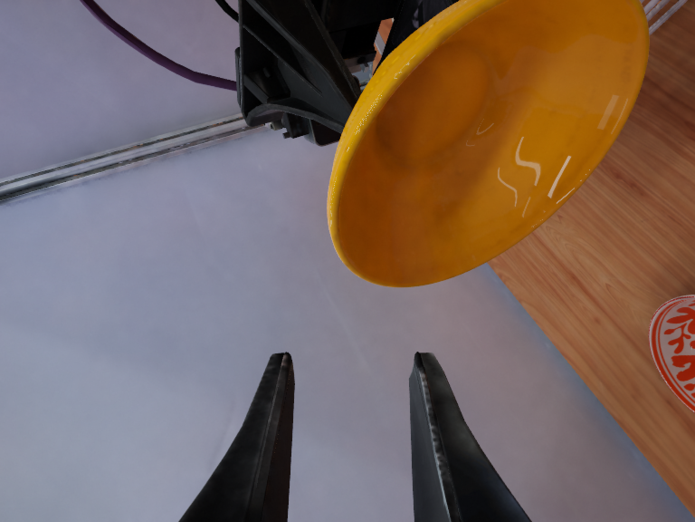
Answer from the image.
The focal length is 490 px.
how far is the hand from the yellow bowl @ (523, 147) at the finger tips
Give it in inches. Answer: 5.4
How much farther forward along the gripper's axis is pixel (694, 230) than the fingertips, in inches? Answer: 10.3
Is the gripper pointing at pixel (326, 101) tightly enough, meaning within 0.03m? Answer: no
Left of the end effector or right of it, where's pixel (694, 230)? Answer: right
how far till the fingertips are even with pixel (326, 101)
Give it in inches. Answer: 4.8
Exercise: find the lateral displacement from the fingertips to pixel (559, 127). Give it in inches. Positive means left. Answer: -3.5
